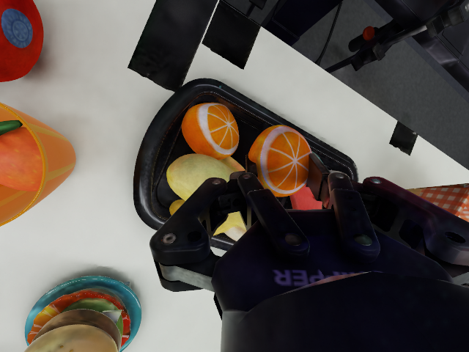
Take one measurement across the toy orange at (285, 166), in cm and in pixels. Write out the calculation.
True size ≈ 5.4 cm
Edges: (266, 128), (298, 191)
Apparent size = √((298 − 266)² + (191 − 128)²) = 71 px
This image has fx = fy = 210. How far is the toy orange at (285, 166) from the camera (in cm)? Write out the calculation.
Depth = focal length × true size / apparent size = 210 × 5.4 / 71 = 16.0 cm
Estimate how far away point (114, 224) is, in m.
0.209
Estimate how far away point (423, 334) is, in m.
0.032
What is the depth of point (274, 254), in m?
0.078
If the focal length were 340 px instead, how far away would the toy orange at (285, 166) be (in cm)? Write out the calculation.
Depth = focal length × true size / apparent size = 340 × 5.4 / 71 = 25.9 cm
